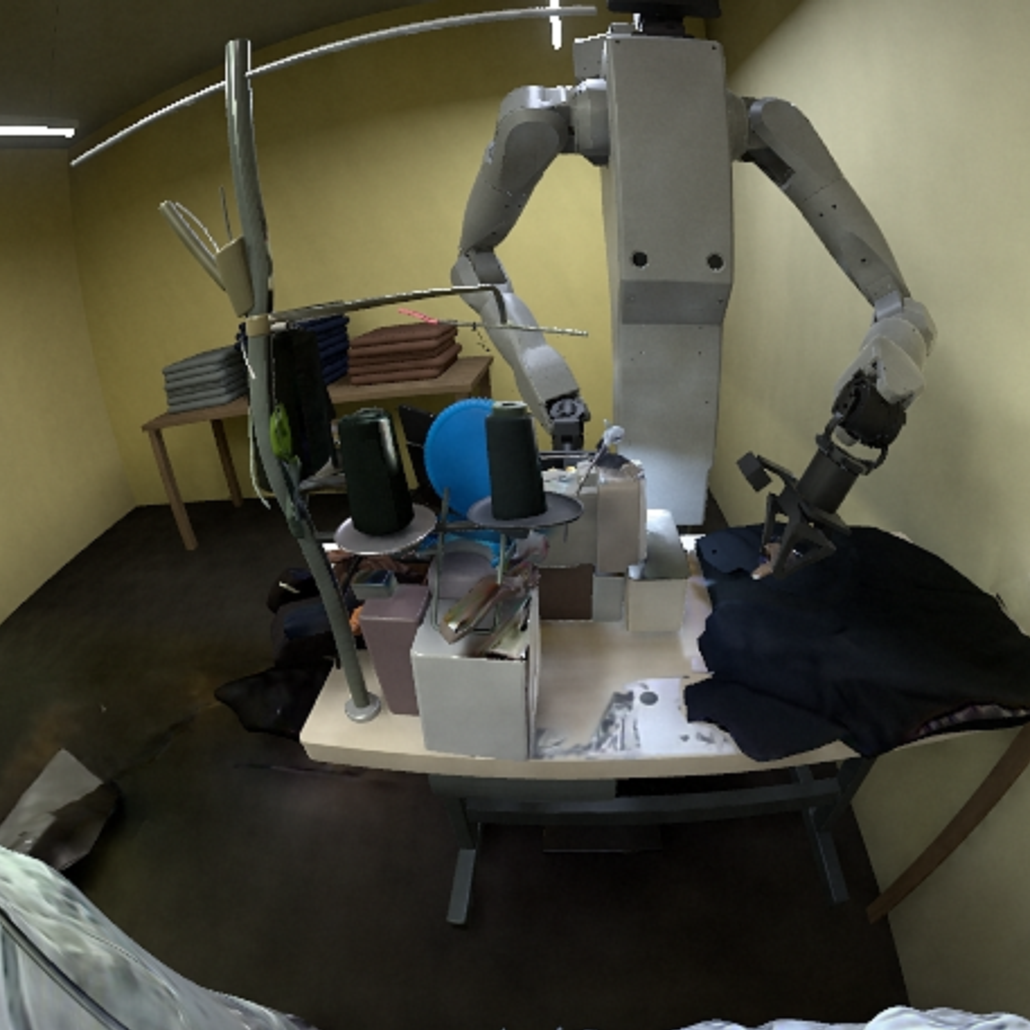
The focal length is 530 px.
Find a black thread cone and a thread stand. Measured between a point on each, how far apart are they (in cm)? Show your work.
Black thread cone: pixel (363, 474), depth ≈ 44.0 cm
Thread stand: pixel (246, 287), depth ≈ 36.5 cm
Offset in the image plane ≈ 18.2 cm
Depth offset = 44.0 - 36.5 = 7.5 cm
Total distance = √(offset in the image plane² + depth offset²) = √(18.2² + 7.5²) = 19.7 cm
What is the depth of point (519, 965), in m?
0.878
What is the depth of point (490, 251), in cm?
105.1
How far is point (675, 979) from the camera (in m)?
0.817
